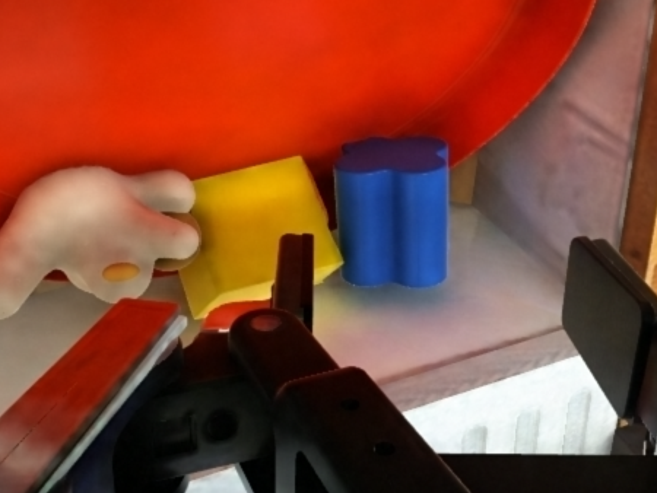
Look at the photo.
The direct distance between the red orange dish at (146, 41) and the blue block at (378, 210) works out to 9.3 cm.
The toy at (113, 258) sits 21.4 cm from the camera.
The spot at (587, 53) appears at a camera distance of 22.0 cm.
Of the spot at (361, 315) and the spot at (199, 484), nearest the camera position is the spot at (199, 484).
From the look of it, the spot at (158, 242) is 21.5 cm from the camera.
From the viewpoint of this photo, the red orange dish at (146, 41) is 18.2 cm away.
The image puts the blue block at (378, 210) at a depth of 24.3 cm.
